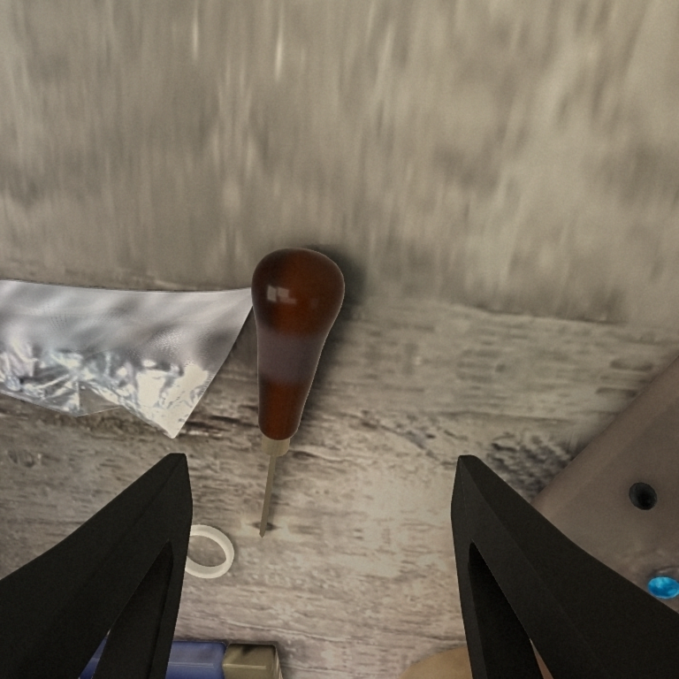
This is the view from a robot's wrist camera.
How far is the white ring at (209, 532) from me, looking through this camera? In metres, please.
0.215 metres.

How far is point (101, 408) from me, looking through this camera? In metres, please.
0.203 metres.

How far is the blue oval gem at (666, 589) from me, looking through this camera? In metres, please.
0.181 metres.

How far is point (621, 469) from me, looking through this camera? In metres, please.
0.171 metres.

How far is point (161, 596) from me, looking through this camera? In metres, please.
0.097 metres.

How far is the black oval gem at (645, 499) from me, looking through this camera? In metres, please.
0.170 metres.

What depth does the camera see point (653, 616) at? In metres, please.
0.063 metres.

